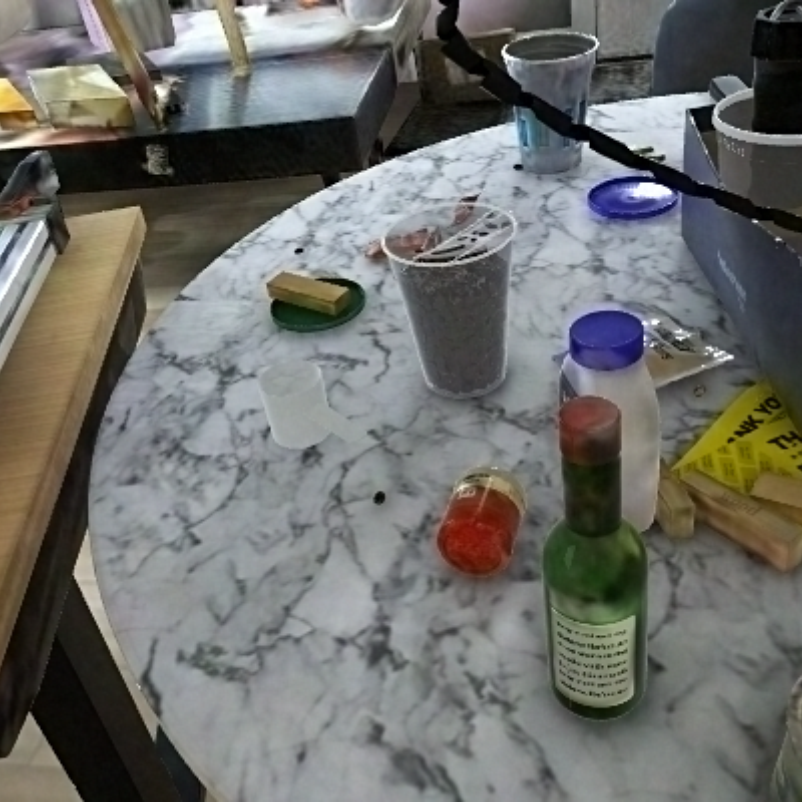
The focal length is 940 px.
What's the green sauce bottle located at (x=616, y=572)'s width in meters? Tell me briefly.

Looks like 0.05 metres.

What's the real length of the cup located at (x=462, y=293), longest dimension in meters? Tell me briefly.

My estimate is 0.14 metres.

Could you tell me whether the cup located at (x=462, y=293) would fit into a gap 0.05 metres wide? Reply YES or NO.

NO

depth from camera for the wooden plank located at (x=756, y=538)
Use meters. Tell me briefly.

The camera is 0.53 metres from the wooden plank located at (x=756, y=538).

What's the camera depth reading for the cup located at (x=462, y=293) in meters? Tell me briefly.

0.64 metres, roughly.

